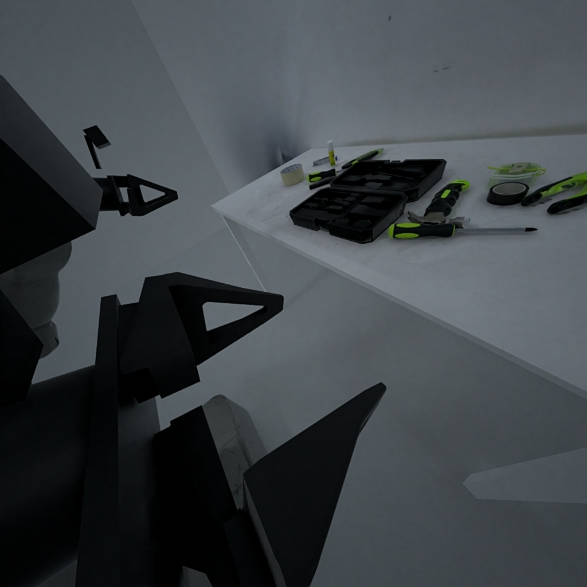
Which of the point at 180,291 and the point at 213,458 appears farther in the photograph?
the point at 180,291

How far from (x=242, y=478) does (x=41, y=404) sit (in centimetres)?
76.4

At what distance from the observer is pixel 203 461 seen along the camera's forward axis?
8.5 cm

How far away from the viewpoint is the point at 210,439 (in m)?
0.092

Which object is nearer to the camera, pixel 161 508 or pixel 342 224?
pixel 161 508

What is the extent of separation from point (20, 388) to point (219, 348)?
105mm

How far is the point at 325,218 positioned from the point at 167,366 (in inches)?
17.74

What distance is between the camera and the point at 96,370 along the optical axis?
0.066 meters

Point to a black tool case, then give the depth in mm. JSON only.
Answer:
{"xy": [375, 200], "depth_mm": 457}

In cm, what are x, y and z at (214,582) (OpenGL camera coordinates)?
(-2.6, -9.4, -6.7)

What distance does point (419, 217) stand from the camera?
0.386 m

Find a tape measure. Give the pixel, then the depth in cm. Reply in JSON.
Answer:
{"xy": [512, 174], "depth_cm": 37.5}

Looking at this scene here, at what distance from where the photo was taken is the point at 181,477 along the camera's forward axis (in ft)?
0.266

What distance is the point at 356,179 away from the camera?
575 mm

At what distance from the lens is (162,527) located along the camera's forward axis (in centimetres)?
6.6

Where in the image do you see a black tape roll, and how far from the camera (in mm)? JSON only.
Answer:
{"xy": [517, 194], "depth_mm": 349}

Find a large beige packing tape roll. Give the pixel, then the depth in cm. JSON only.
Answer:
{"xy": [290, 175], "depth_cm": 74.4}

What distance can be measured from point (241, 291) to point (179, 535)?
11.2 centimetres

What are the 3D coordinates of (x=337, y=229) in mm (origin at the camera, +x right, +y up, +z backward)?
(92, 136, -436)

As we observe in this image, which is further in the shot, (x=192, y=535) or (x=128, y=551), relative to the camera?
(x=192, y=535)

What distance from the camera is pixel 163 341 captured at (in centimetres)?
8.0
